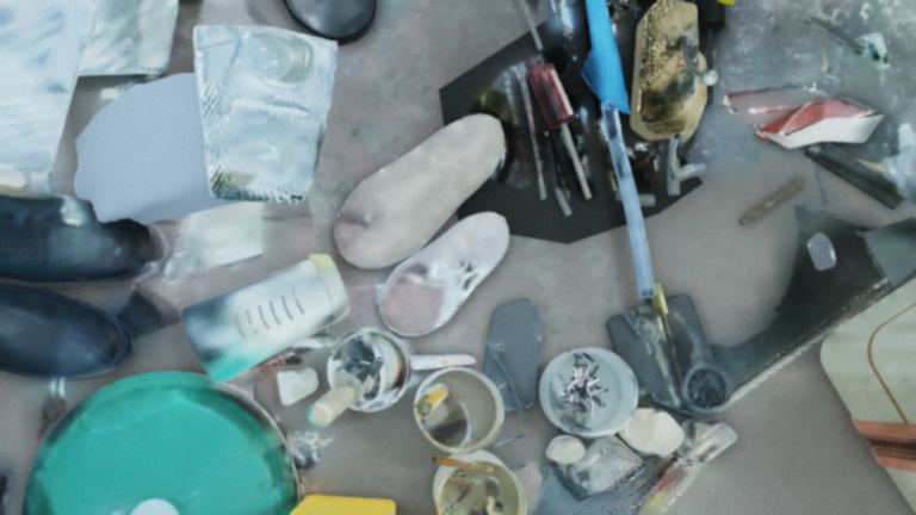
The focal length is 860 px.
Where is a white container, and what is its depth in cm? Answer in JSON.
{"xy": [273, 301], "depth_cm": 77.5}
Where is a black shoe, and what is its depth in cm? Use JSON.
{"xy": [61, 329], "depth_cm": 80.2}
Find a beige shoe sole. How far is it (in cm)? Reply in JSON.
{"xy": [433, 171], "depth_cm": 82.6}
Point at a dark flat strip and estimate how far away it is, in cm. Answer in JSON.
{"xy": [893, 192], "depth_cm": 90.5}
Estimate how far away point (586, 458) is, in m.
0.83
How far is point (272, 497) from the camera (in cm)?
80.2
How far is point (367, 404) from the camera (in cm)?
77.3
